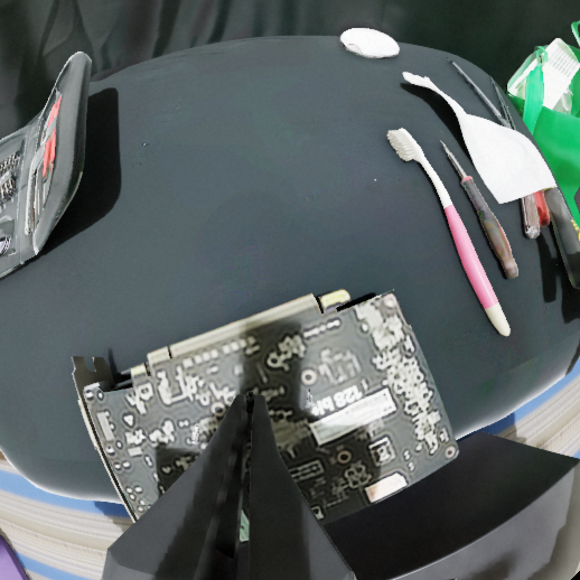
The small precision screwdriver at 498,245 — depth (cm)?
It's 17.3 cm away.
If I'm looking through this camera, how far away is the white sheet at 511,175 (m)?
Depth: 0.188 m.
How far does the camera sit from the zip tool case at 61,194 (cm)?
Roughly 12.6 cm from the viewpoint.
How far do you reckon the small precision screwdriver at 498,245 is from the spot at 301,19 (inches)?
12.0 in
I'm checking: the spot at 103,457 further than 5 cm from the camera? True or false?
true
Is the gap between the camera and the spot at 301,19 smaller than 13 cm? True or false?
false
